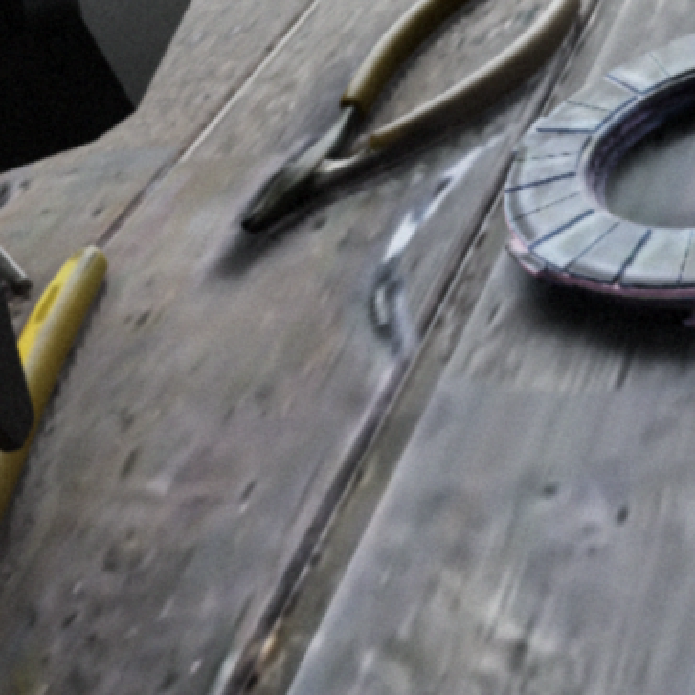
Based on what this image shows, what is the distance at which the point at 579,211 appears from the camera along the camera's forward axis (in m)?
0.23

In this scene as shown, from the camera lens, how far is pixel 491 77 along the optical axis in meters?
0.30

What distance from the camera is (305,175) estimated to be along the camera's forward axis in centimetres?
30.0

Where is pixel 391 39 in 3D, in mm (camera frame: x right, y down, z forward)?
(14, -98, 341)

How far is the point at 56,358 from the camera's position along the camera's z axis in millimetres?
284

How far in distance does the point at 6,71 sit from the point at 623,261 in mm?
121

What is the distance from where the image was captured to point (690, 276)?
0.20 m

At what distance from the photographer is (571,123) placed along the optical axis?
0.26 meters

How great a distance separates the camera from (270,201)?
0.983 ft

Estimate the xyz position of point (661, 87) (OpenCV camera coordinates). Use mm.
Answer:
(74, -61, 256)

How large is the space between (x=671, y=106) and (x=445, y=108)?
62 millimetres

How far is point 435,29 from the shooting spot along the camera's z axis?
35.5 cm
